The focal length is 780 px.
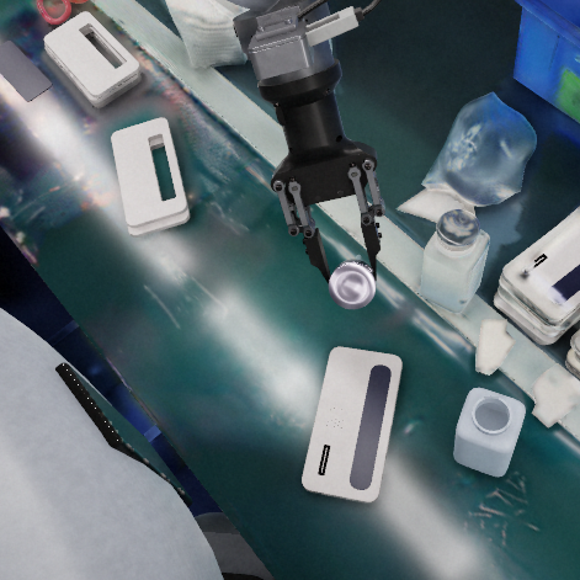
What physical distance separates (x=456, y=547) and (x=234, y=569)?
0.578m

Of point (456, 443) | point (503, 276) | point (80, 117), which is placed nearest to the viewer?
point (456, 443)

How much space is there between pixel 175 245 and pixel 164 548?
2.073ft

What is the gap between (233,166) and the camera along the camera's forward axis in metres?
1.004

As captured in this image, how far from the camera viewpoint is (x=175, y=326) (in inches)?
35.67

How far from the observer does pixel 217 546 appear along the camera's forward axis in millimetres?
1254

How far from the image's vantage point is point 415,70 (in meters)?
1.037

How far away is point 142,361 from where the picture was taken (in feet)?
2.926

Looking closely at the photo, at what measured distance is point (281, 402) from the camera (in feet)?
2.763

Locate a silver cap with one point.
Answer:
(354, 285)

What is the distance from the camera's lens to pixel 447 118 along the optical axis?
38.96 inches

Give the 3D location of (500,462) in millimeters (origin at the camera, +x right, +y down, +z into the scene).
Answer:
(195, 159, 720)

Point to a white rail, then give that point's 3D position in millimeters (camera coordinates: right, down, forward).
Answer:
[265,131], at (-32, -207, 1011)

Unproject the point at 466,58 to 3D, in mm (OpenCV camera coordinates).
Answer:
(236, -310, 1039)

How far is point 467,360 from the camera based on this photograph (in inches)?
32.75

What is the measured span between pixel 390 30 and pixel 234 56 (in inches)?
8.71

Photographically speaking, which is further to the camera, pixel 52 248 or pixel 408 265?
pixel 52 248

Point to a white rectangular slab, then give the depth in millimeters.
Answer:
(371, 376), 831 millimeters

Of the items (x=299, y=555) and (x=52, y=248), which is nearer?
(x=299, y=555)

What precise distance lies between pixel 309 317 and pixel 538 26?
43.0 cm
